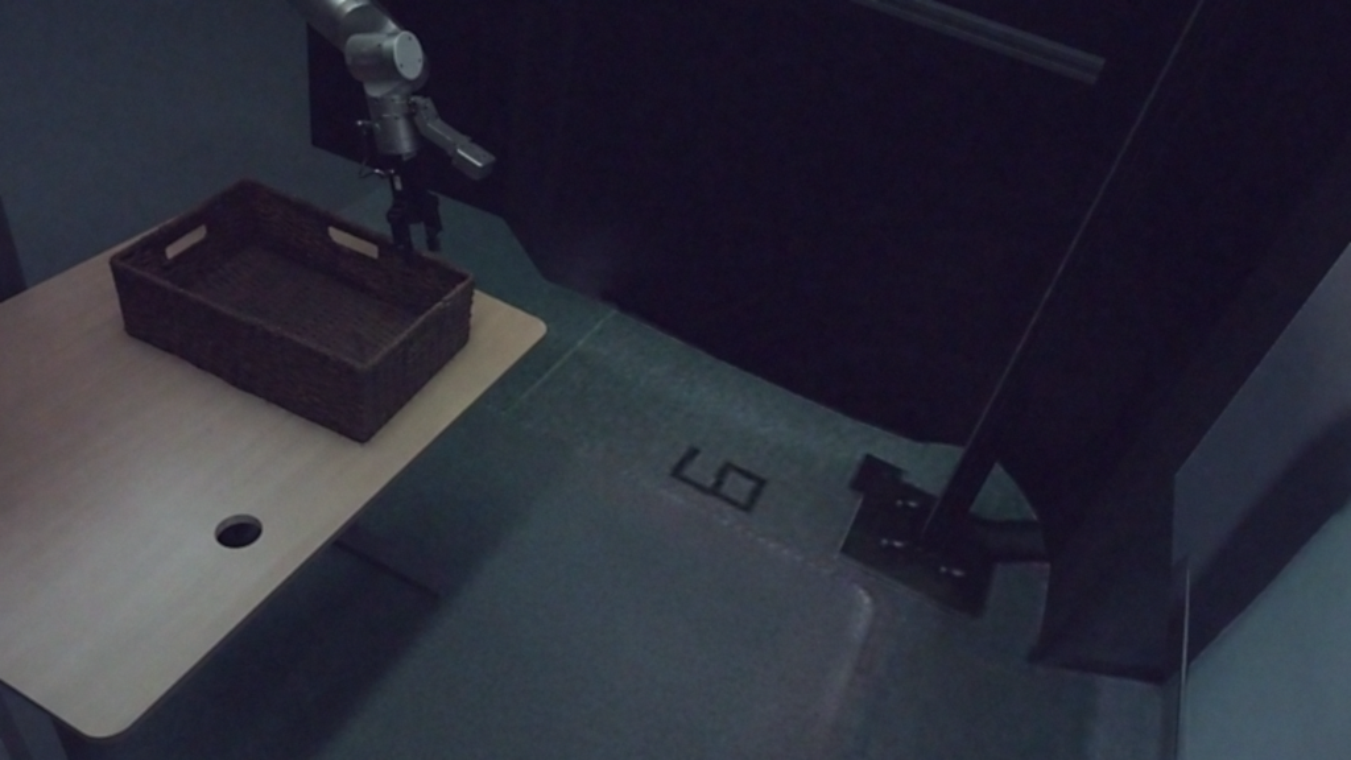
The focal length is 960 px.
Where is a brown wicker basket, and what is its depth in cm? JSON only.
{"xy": [267, 264], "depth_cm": 144.1}
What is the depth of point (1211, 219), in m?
1.76
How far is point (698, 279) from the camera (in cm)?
236.4
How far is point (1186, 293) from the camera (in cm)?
181.0
